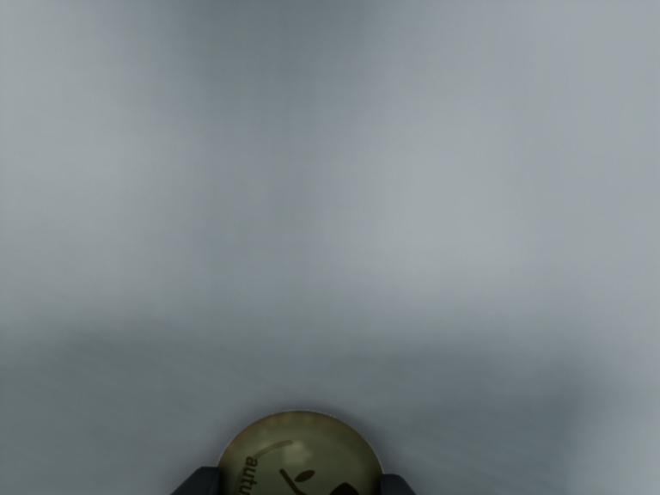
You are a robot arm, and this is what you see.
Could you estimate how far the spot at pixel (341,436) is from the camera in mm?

106 millimetres.

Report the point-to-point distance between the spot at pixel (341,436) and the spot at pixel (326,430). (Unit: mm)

2 millimetres.

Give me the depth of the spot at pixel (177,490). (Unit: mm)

97 millimetres.

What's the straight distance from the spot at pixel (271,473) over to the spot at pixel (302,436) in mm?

7 millimetres.

